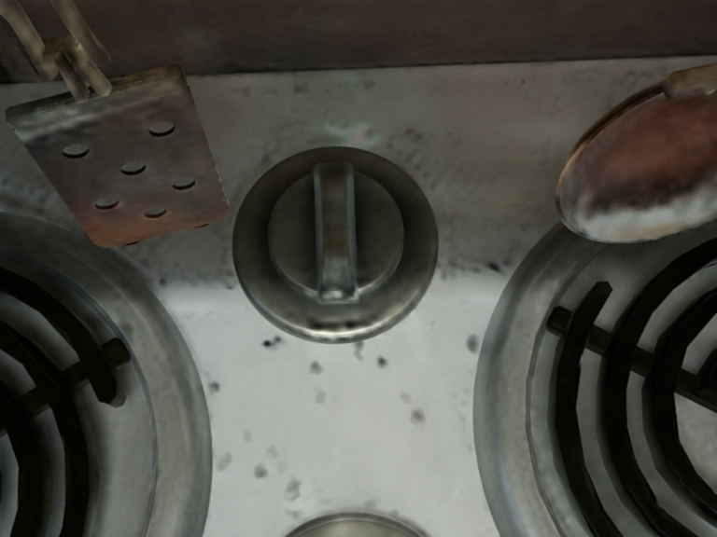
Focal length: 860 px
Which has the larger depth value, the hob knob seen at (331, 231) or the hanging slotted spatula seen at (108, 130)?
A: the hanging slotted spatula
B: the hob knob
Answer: B
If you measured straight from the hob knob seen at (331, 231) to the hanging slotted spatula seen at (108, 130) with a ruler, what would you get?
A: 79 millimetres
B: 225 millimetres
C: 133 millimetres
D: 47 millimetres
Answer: A
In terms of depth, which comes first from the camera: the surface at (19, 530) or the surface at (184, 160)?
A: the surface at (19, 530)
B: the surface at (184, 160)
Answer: B
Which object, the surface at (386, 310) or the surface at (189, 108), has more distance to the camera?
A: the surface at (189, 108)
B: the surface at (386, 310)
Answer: B
